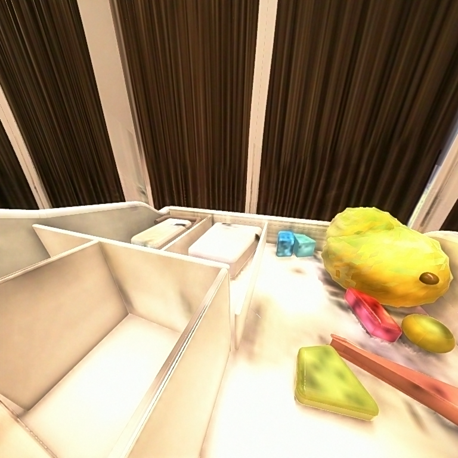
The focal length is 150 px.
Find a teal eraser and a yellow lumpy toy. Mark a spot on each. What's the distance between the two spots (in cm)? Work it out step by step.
Teal eraser: at (302, 247), depth: about 11.6 cm
Yellow lumpy toy: at (374, 264), depth: about 6.9 cm
Offset in the image plane: about 1.0 cm
Depth offset = 11.6 - 6.9 = 4.7 cm
Straight-line distance = sqrt(offset in the image plane^2 + depth offset^2) = sqrt(1.0^2 + 4.7^2) = 4.8 cm
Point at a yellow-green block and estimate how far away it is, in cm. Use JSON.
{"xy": [338, 390], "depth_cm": 4.4}
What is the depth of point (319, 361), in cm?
5.1
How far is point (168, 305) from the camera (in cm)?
6.1
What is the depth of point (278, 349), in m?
0.061
